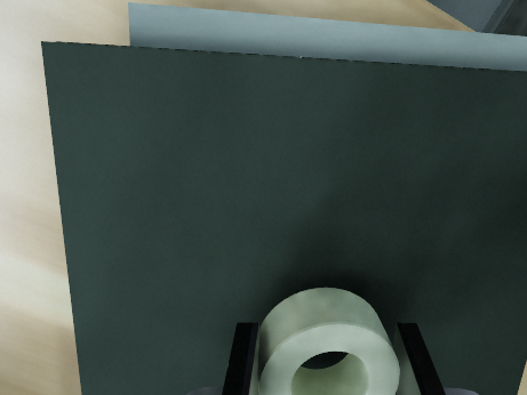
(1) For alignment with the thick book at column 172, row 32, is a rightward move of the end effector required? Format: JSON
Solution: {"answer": false}
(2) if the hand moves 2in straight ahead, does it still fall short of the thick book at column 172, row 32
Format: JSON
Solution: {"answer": false}
